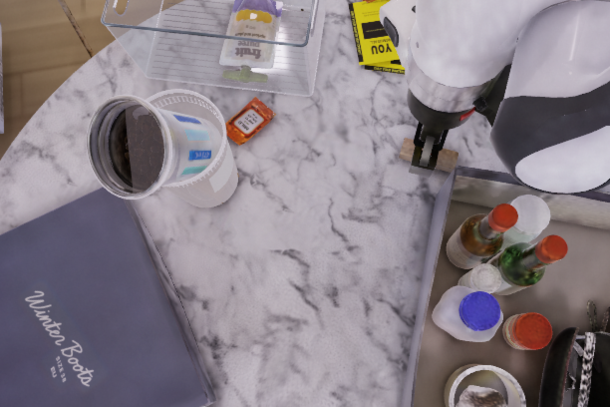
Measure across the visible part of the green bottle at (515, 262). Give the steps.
Real size ≈ 4.9 cm
Opposite edges: (509, 245), (526, 288)
Apparent size = √((526 - 509)² + (288 - 245)²) = 46 px
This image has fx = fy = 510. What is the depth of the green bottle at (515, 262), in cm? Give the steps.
Depth = focal length · real size / apparent size = 510 · 4.9 / 46 = 54.3 cm
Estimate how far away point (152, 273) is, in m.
0.65
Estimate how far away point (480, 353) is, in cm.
63.3
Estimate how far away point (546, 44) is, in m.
0.35
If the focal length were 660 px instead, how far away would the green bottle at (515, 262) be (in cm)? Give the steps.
Depth = focal length · real size / apparent size = 660 · 4.9 / 46 = 70.3 cm
